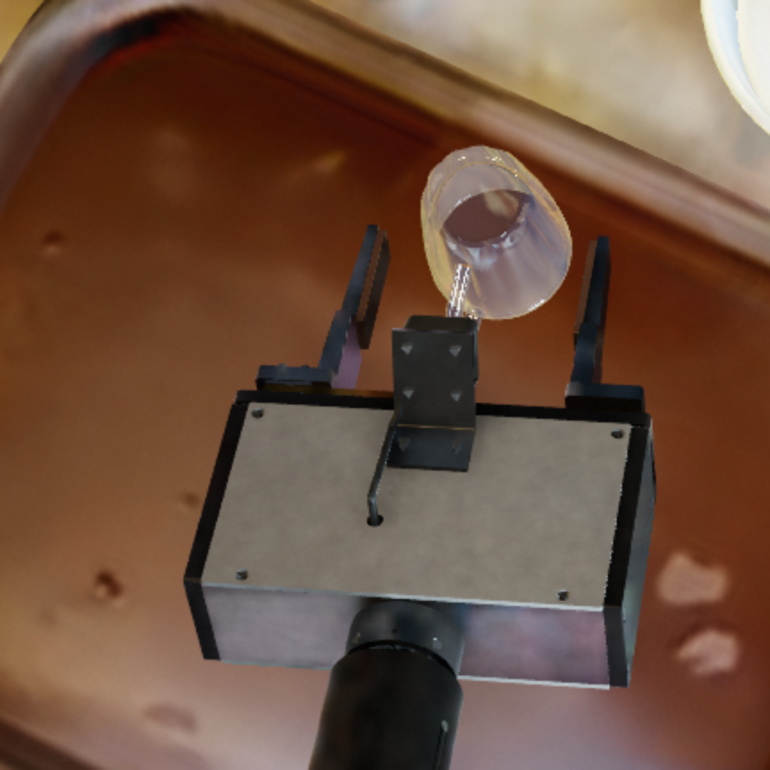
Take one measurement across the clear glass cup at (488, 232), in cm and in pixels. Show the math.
Actual size ≈ 5.3 cm
Edge pixels: (426, 253), (559, 209)
Size in the image = sqrt((559 - 426)^2 + (253 - 209)^2) = 140 px
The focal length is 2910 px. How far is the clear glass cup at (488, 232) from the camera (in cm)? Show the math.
Distance = focal length * actual size / size in the image = 2910 * 5.3 / 140 = 110.2 cm
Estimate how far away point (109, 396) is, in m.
1.088
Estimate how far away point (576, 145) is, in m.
1.083
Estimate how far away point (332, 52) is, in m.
1.107
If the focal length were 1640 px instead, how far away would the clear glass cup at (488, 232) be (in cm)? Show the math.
Distance = focal length * actual size / size in the image = 1640 * 5.3 / 140 = 62.1 cm
